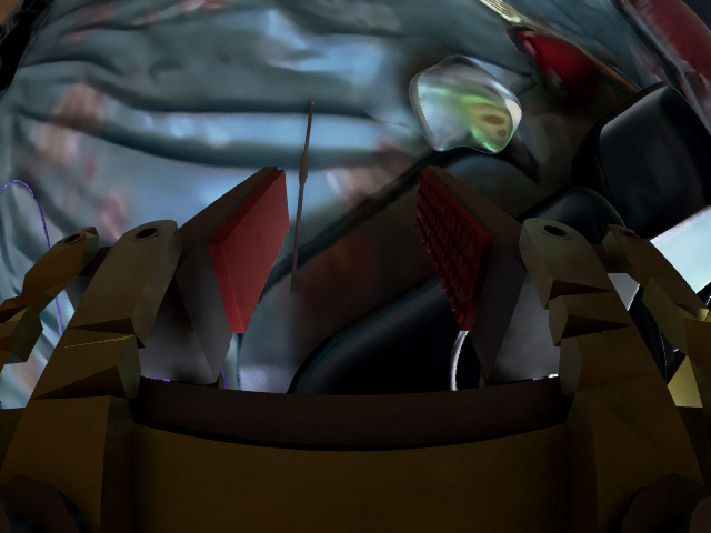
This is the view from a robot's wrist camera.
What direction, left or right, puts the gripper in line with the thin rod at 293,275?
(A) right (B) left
(B) left
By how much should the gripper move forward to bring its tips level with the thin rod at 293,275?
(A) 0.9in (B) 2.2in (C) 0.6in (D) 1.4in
(B) 2.2in
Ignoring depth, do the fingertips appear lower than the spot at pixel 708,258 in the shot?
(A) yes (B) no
(B) no
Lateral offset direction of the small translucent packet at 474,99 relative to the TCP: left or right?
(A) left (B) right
(B) right
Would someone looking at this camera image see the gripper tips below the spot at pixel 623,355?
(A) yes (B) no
(B) no
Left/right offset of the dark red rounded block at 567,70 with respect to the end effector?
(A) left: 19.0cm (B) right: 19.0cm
(B) right: 19.0cm
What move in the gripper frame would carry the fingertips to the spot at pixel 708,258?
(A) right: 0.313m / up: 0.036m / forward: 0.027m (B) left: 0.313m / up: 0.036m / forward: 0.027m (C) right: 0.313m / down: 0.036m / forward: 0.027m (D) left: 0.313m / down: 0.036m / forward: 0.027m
(C) right: 0.313m / down: 0.036m / forward: 0.027m
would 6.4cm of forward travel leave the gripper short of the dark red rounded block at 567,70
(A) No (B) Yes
(B) Yes
